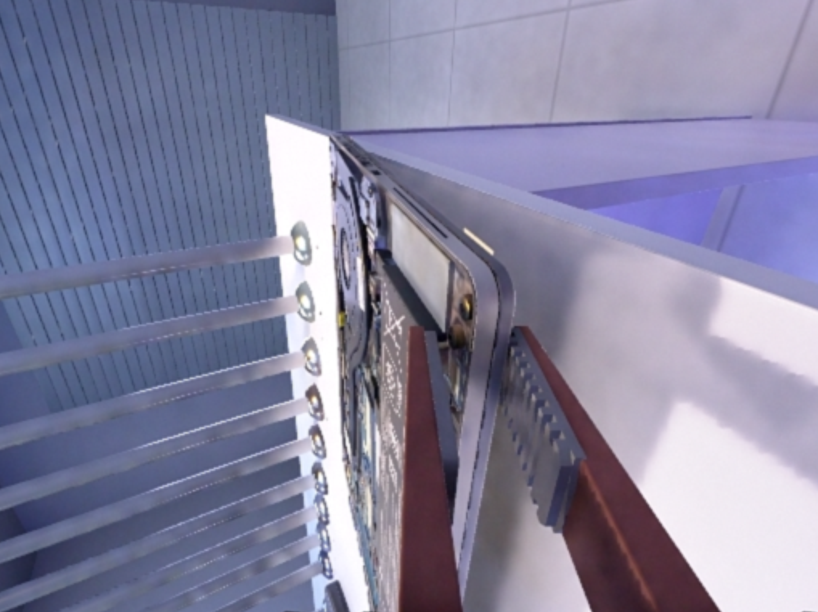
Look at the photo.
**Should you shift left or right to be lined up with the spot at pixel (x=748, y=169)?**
Right

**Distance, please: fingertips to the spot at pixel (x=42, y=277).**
41.3 cm

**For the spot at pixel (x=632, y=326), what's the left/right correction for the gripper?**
Right by 5.4 cm

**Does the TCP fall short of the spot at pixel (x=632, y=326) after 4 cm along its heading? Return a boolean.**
False

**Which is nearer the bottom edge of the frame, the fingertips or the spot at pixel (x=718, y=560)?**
The spot at pixel (x=718, y=560)

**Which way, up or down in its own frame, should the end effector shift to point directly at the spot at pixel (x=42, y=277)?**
Down

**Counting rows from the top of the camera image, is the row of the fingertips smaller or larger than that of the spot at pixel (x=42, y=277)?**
Larger

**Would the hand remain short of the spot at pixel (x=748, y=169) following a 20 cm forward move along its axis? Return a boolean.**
True

